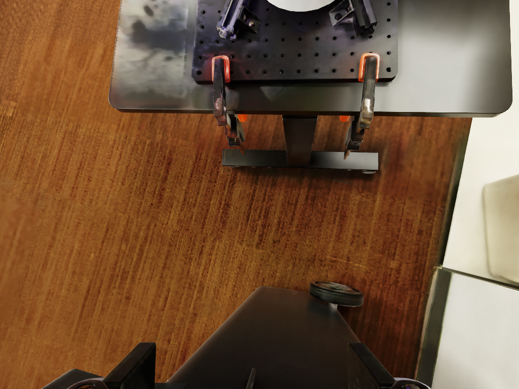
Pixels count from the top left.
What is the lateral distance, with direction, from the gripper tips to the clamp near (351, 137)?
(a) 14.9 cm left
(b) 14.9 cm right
b

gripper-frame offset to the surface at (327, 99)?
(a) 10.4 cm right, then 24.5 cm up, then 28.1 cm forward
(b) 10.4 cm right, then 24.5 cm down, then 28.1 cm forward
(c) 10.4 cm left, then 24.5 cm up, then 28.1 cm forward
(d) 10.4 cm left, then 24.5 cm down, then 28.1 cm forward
a

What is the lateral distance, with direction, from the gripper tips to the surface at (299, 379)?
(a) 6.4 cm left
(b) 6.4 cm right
b

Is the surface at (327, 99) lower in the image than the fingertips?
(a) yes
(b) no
b

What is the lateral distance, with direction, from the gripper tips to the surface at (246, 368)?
1.8 cm left.

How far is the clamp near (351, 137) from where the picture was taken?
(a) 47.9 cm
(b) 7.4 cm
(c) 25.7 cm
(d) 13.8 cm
a

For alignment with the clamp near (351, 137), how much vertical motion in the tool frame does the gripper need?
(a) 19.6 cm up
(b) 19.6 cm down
a

